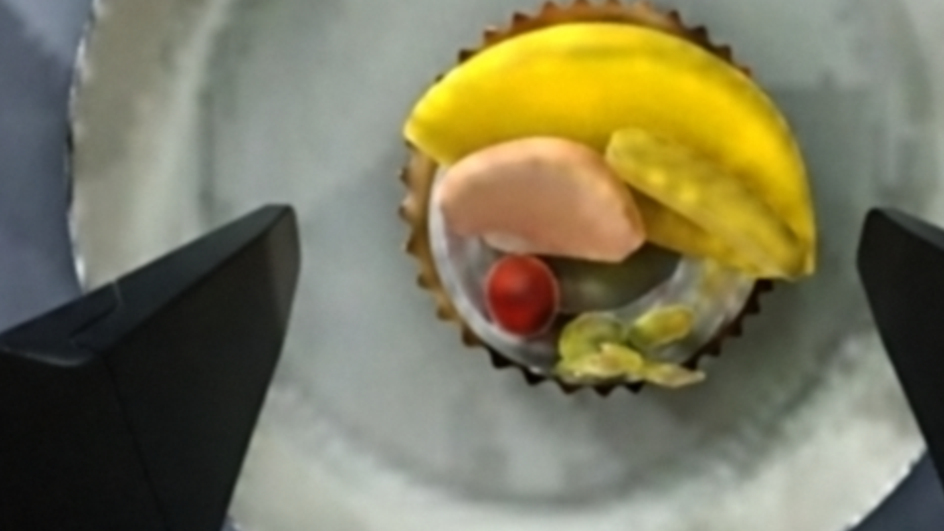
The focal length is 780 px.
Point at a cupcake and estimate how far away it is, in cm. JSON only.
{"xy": [661, 187], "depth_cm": 9.7}
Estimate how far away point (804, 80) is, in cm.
16.3
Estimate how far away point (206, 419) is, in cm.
8.2
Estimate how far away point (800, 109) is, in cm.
16.3
